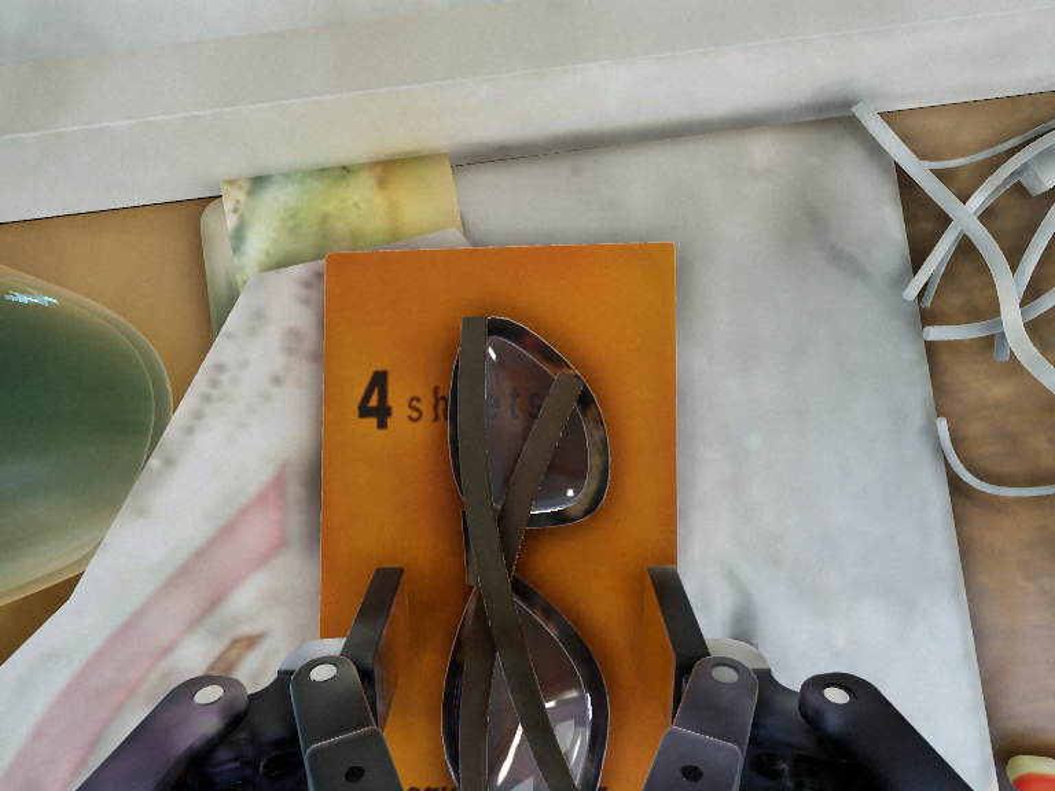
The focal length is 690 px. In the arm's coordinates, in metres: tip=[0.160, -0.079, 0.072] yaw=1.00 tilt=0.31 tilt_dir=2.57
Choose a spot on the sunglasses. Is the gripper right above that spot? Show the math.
Sunglasses: at (502, 397)
Going straight down, the gripper lands at: (525, 588)
Offset right in the picture ≈ -0.006 m
Offset up in the picture ≈ 0.051 m
Picture right, in the arm's axes = (cos(yaw), sin(yaw)) = (cos(1.00), sin(1.00)) = (0.540, 0.841)
Picture up, in the arm's axes = (-sin(yaw), cos(yaw)) = (-0.841, 0.540)
Move = offset right × picture right + offset up × picture up = -0.006 × (0.540, 0.841) + 0.051 × (-0.841, 0.540) = (-0.046, 0.022) m
Target = tip + move = (0.160, -0.079) + (-0.046, 0.022) = (0.114, -0.057) m
Length of the move = √((-0.046)² + 0.022²) = 0.051 m
Lined up (within 0.02 m)? 0.051 ≥ 0.02, so no
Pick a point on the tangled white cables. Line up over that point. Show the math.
Tangled white cables: at (1036, 157)
Going straight down, the gripper lands at: (525, 588)
Offset right in the picture ≈ 0.160 m
Offset up in the picture ≈ 0.128 m
Picture right, in the arm's axes = (cos(yaw), sin(yaw)) = (cos(1.00), sin(1.00)) = (0.540, 0.841)
Picture up, in the arm's axes = (-sin(yaw), cos(yaw)) = (-0.841, 0.540)
Move = offset right × picture right + offset up × picture up = 0.160 × (0.540, 0.841) + 0.128 × (-0.841, 0.540) = (-0.021, 0.204) m
Target = tip + move = (0.160, -0.079) + (-0.021, 0.204) = (0.139, 0.125) m
Length of the move = √((-0.021)² + 0.204²) = 0.205 m
Already lined up (within 0.02 m)? 0.205 ≥ 0.02, so no
